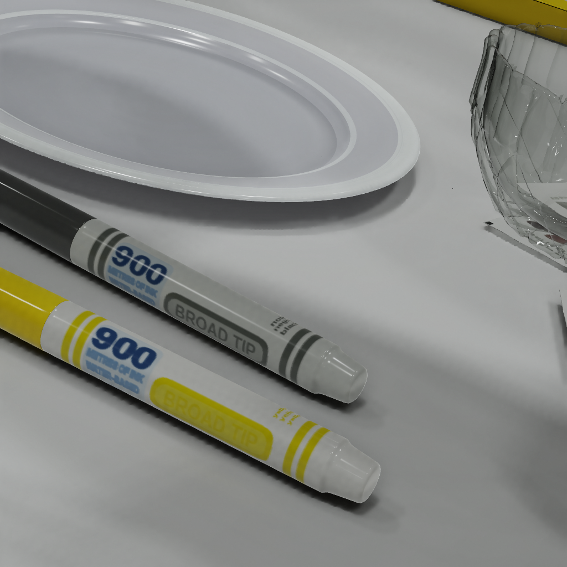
the gray marker located at x=123, y=266 observed depth: 19 inches.
distance to the spot at x=116, y=9 minus distance to the yellow marker located at x=231, y=409: 10 inches.
distance from camera to the spot at x=43, y=73: 25 inches.
foreground pick, the spot at x=400, y=83 vs the spot at x=96, y=561: The spot at x=96, y=561.
range the spot at x=475, y=205 to the yellow marker located at x=231, y=409: 8 inches.
Euclidean the spot at x=96, y=561–the gray marker located at x=123, y=266: 5 inches.
